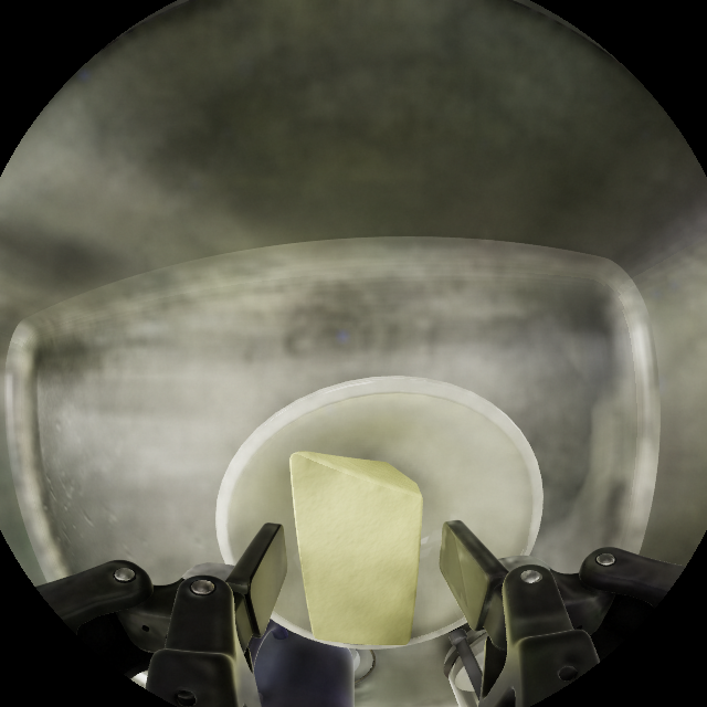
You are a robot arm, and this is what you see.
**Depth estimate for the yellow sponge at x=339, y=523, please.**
Around 7.2 cm.

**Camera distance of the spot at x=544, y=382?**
Around 13.1 cm.

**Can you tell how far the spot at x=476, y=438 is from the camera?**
Around 9.0 cm.

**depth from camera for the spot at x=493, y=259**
Around 12.2 cm.

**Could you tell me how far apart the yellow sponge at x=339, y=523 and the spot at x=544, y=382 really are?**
Around 13.3 cm.

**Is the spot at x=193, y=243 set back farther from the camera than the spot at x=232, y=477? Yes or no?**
Yes.

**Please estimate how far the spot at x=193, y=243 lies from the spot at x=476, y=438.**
Around 13.7 cm.

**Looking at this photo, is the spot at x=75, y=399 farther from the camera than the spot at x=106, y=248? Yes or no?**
Yes.

